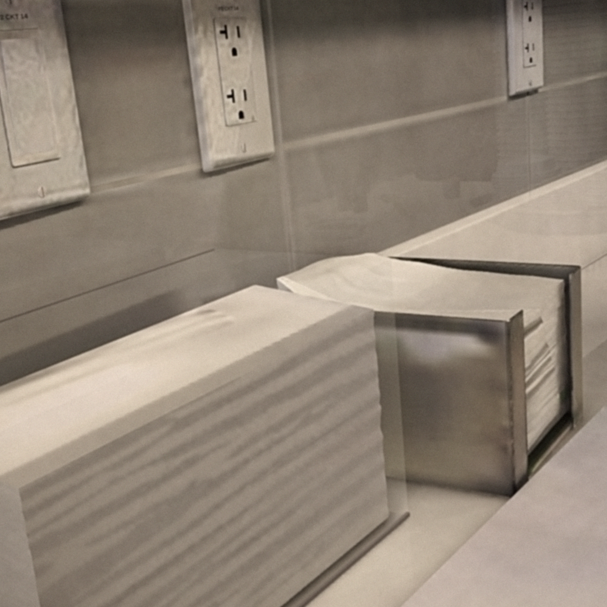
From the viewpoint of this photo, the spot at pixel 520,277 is 688 mm away.
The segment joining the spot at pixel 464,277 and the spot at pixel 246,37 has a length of 220 mm.
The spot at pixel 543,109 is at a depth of 1037 mm.
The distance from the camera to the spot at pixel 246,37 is 652 mm.
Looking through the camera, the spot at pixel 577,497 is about 578 mm away.
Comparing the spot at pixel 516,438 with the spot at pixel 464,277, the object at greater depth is the spot at pixel 464,277.
